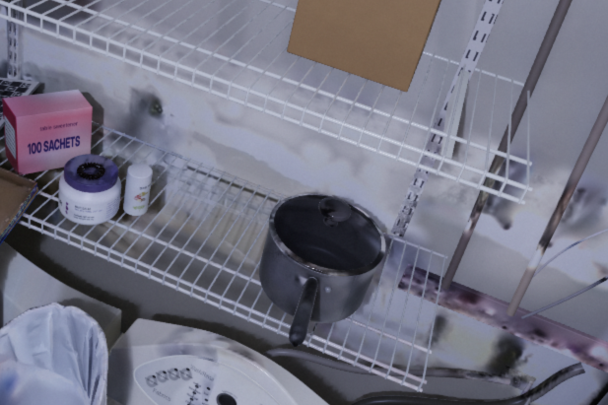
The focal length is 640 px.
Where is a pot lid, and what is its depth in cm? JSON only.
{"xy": [342, 240], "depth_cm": 97.8}
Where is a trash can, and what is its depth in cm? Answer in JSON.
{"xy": [16, 383], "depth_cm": 99.8}
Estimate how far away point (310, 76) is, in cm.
113.5
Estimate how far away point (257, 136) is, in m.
1.234
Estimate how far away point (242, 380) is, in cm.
111.3
